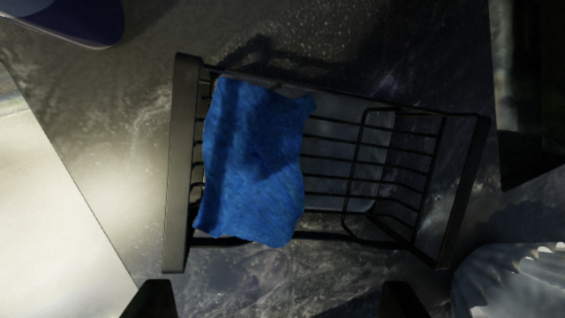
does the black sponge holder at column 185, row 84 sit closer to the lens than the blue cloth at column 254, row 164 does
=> yes
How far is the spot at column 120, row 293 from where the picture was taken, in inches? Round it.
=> Roughly 14 in from the viewpoint.
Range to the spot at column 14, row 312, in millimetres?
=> I'd estimate 329 mm.
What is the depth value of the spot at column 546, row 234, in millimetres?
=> About 323 mm.
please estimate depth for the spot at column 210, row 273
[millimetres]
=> The depth is 222 mm.
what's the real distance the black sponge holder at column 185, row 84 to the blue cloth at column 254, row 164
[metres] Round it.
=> About 0.06 m, straight-line.
